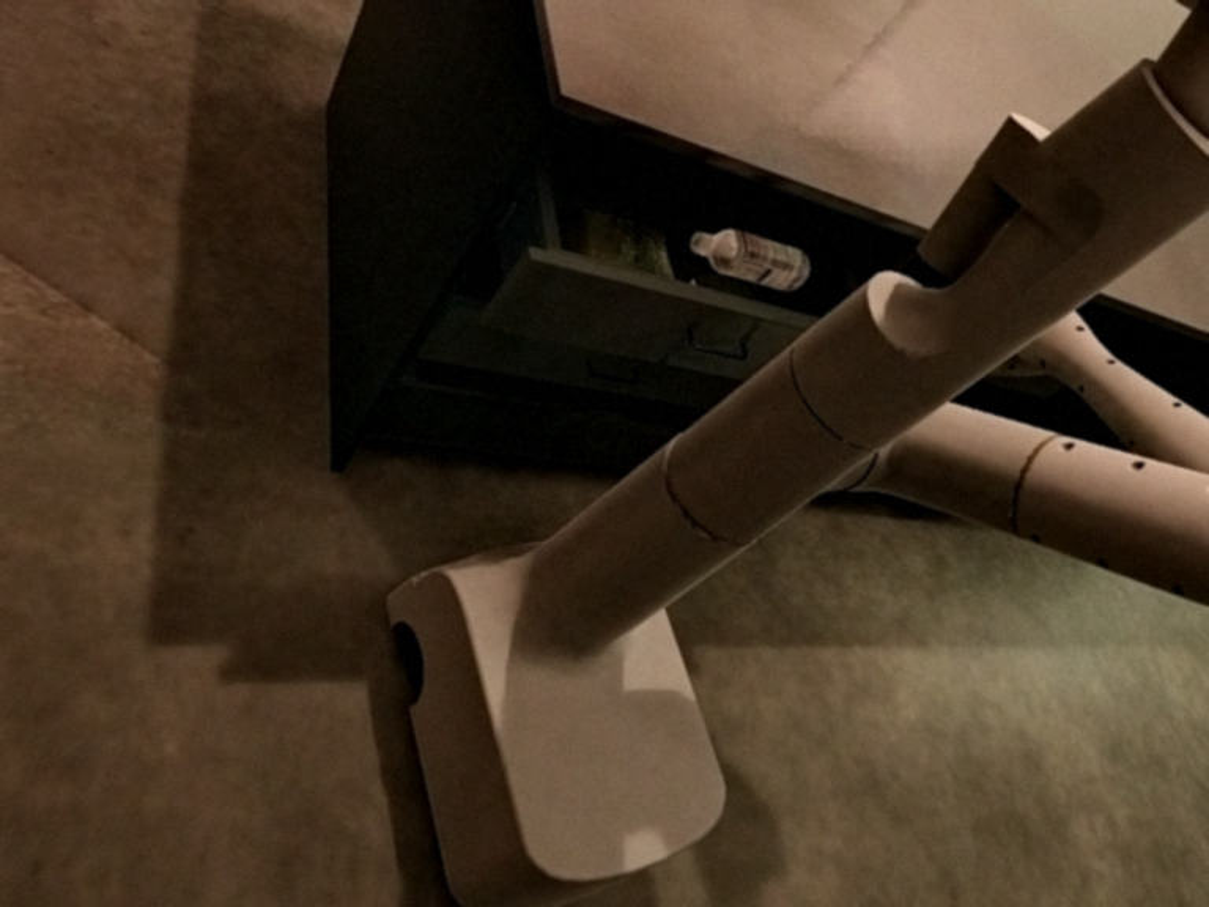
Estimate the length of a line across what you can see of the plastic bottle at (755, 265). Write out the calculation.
Physical size ≈ 6.7 cm
Opposite edges: (751, 281), (763, 237)
Size in pixels = sqrt((763 - 751)^2 + (281 - 237)^2) = 46 px
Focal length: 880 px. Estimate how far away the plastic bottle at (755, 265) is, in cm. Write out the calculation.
Depth = focal length * physical size / size in pixels = 880 * 6.7 / 46 = 128.2 cm
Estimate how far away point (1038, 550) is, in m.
2.554
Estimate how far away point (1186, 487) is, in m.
0.766
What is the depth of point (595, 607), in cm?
115.6
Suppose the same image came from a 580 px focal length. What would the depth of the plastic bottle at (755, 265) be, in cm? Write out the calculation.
Depth = focal length * physical size / size in pixels = 580 * 6.7 / 46 = 84.5 cm
